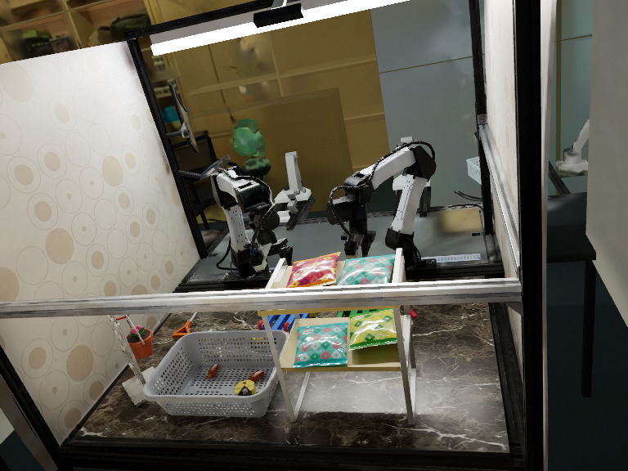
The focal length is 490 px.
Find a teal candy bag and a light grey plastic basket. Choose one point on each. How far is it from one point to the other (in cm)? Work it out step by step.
Teal candy bag: at (328, 344), depth ≈ 113.9 cm
Light grey plastic basket: at (253, 401), depth ≈ 115.3 cm
Gap across the image ≈ 22.5 cm
Depth gap = 115.3 - 113.9 = 1.4 cm
Distance = √(gap across the image² + depth gap²) = √(22.5² + 1.4²) = 22.5 cm
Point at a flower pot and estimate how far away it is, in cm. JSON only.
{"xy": [140, 343], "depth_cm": 136.0}
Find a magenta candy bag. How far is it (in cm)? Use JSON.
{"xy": [314, 271], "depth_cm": 110.8}
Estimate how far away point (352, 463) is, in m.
1.081
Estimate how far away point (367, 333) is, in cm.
113.4
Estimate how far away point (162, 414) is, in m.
1.323
